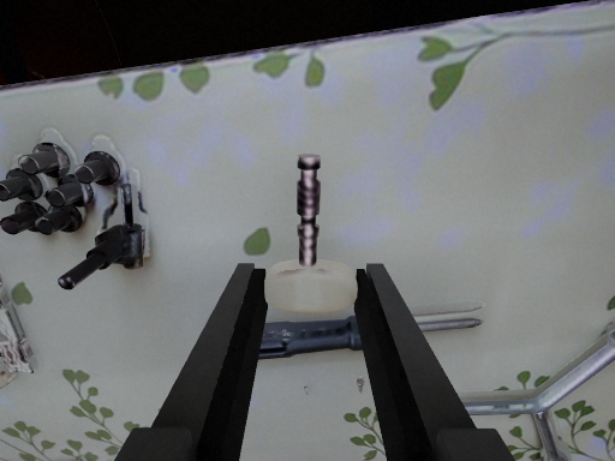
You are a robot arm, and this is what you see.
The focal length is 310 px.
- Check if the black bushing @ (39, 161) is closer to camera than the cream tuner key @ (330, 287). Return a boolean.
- False
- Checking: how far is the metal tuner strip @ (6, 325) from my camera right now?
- 16.1 cm.
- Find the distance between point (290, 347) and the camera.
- 15.0 cm.
